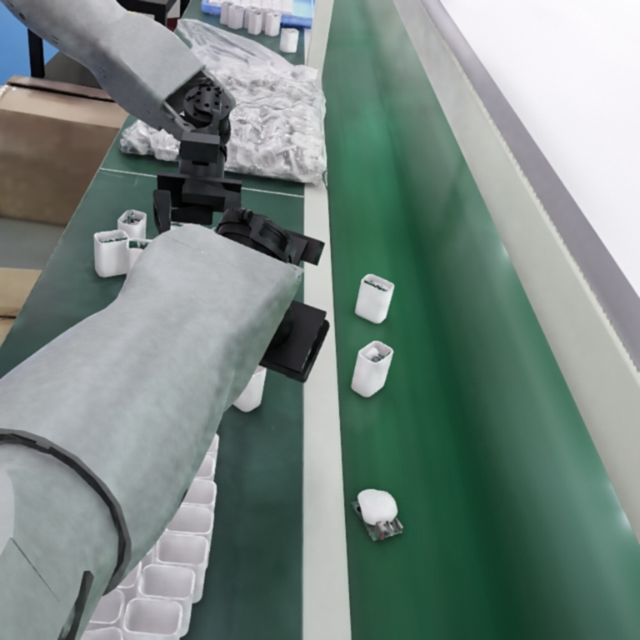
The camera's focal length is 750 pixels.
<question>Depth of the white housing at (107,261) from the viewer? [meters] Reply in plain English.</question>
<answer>Along the camera's viewing axis, the white housing at (107,261) is 1.005 metres out.</answer>
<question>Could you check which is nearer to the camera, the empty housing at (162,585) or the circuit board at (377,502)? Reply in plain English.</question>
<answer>From the camera's viewpoint, the closer of the empty housing at (162,585) and the circuit board at (377,502) is the empty housing.</answer>
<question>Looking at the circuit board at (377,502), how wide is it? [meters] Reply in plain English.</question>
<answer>The real-world width of the circuit board at (377,502) is close to 0.039 metres.</answer>
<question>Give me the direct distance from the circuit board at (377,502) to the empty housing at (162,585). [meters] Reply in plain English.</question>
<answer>In the real scene, the circuit board at (377,502) and the empty housing at (162,585) are separated by 0.231 metres, point to point.</answer>
